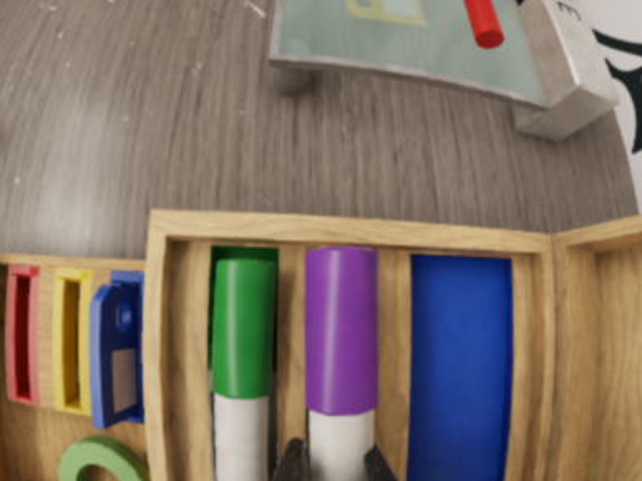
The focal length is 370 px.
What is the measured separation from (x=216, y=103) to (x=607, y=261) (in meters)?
0.217

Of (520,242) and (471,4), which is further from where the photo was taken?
(471,4)

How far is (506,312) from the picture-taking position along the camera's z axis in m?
0.129

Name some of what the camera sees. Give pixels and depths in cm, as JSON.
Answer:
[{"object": "green marker", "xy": [241, 423], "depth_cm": 9.3}, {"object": "purple-capped marker", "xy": [337, 427], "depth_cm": 7.8}, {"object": "blue tag", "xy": [107, 365], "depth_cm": 12.2}]

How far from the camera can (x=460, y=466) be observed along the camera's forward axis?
0.376 ft

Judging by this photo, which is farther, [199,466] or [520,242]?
[520,242]

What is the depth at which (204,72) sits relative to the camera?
20.1cm

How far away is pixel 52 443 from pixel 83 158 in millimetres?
160

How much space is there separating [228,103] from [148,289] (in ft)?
0.448

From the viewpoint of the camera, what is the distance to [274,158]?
196mm

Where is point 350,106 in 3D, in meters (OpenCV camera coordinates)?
(0.017, -0.080, 0.210)

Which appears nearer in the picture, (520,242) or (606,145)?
(520,242)

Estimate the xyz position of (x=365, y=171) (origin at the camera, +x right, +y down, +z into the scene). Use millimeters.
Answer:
(25, -39, 202)

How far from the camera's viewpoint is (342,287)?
8.3cm

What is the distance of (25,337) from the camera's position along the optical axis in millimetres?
143

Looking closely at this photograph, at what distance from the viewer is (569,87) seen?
168 millimetres

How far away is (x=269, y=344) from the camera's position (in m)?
0.102

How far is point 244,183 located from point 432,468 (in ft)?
0.530
